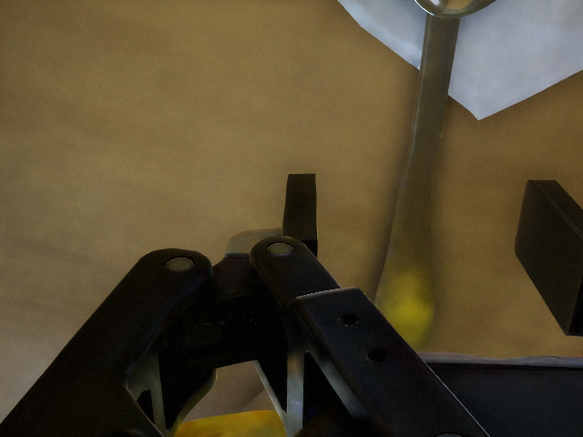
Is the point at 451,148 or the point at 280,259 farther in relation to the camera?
the point at 451,148

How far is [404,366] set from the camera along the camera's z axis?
0.281 feet

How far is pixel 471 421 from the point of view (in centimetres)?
7.7

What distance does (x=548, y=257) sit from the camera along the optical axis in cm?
14.8

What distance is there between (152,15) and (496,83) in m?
0.092

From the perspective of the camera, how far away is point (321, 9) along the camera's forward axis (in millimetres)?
163

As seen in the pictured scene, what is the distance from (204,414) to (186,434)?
0.040 metres

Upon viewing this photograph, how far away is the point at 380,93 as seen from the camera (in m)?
0.177

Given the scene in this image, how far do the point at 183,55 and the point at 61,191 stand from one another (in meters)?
0.064

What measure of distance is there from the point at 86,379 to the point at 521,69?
0.432 ft

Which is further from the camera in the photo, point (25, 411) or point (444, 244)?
point (444, 244)

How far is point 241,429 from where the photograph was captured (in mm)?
222

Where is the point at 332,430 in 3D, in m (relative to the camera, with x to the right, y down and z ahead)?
(0.005, 0.028, 0.084)

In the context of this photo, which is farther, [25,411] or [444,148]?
[444,148]

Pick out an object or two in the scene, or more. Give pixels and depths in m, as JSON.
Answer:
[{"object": "spoon", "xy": [400, 286], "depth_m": 0.213}]

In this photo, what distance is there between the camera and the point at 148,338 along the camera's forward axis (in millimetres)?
98

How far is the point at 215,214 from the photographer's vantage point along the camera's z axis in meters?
0.206

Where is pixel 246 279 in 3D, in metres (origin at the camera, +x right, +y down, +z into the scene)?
(-0.009, 0.012, 0.122)
